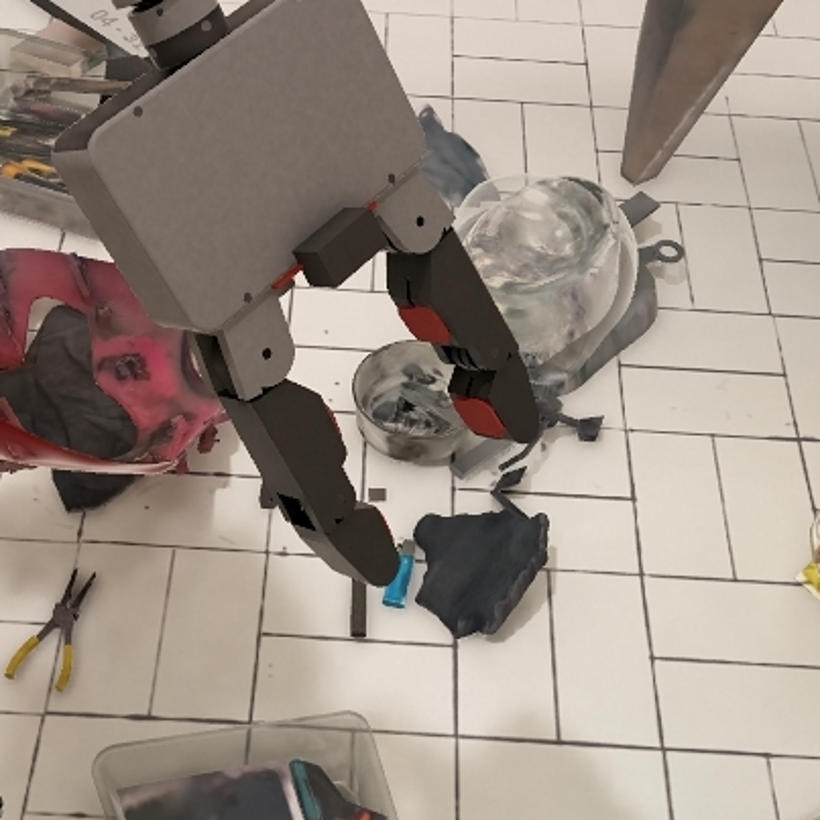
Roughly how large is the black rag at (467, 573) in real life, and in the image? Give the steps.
True size ≈ 11.7 cm
Edge pixels: (423, 575), (536, 572)
Apparent size = √((536 - 423)² + (575 - 572)²) = 113 px
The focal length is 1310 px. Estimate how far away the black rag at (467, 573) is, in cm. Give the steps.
Distance = focal length × true size / apparent size = 1310 × 11.7 / 113 = 135.6 cm
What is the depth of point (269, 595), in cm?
135.8
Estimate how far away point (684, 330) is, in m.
1.618
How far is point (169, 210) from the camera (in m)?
0.627
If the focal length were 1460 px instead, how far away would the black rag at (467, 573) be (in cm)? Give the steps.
Distance = focal length × true size / apparent size = 1460 × 11.7 / 113 = 151.2 cm
